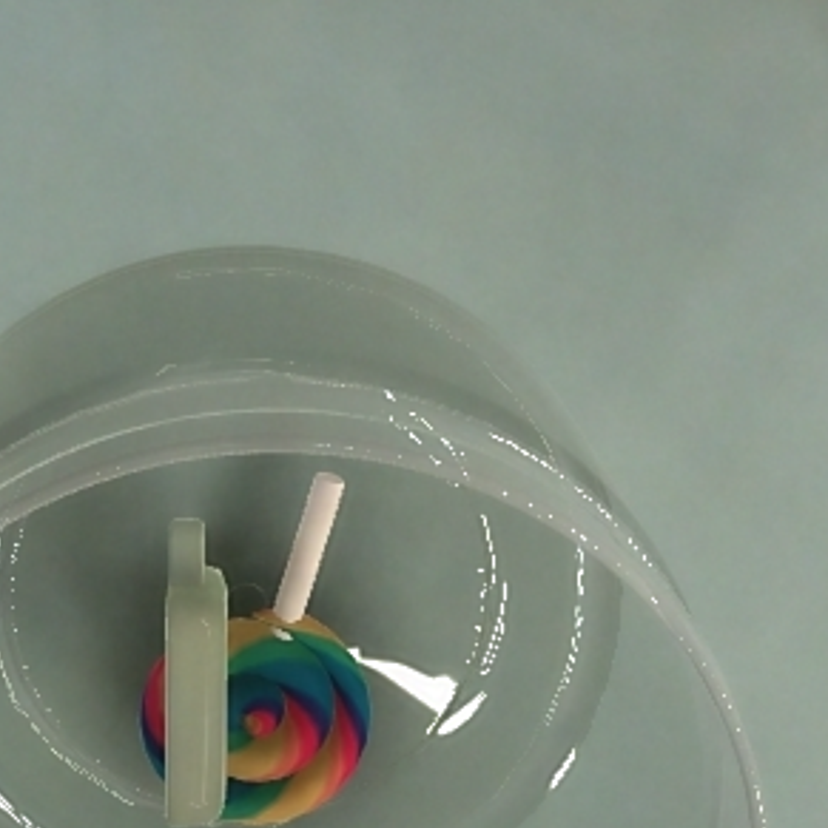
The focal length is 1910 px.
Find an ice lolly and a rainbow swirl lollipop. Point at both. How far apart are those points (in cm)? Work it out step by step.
Ice lolly: pixel (209, 772), depth ≈ 19.5 cm
Rainbow swirl lollipop: pixel (277, 746), depth ≈ 21.0 cm
Offset in the image plane ≈ 0.8 cm
Depth offset = 21.0 - 19.5 = 1.5 cm
Total distance = sqrt(offset in the image plane^2 + depth offset^2) = sqrt(0.8^2 + 1.5^2) = 1.7 cm
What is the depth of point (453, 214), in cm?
20.2
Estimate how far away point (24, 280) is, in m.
0.205
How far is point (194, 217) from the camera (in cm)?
20.2
